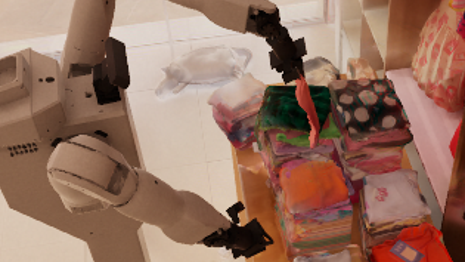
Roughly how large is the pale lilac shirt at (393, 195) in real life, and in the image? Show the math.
True span ≈ 16.8 cm
Edges: (364, 202), (419, 190)
Span in pixels = sqrt((419 - 364)^2 + (202 - 190)^2) = 56 px
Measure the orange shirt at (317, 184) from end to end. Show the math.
True span ≈ 17.5 cm
Edges: (285, 192), (343, 178)
Span in pixels = sqrt((343 - 285)^2 + (192 - 178)^2) = 60 px
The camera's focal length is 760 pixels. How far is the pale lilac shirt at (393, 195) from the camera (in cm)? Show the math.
Distance = focal length * true span / span in pixels = 760 * 16.8 / 56 = 228.0 cm
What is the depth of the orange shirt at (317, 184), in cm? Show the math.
Distance = focal length * true span / span in pixels = 760 * 17.5 / 60 = 221.7 cm
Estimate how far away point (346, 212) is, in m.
2.21
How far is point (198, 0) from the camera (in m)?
1.91
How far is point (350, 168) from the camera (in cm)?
234.5
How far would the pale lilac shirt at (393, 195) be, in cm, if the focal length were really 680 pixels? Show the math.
Distance = focal length * true span / span in pixels = 680 * 16.8 / 56 = 204.0 cm
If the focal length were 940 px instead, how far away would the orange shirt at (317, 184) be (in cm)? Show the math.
Distance = focal length * true span / span in pixels = 940 * 17.5 / 60 = 274.2 cm
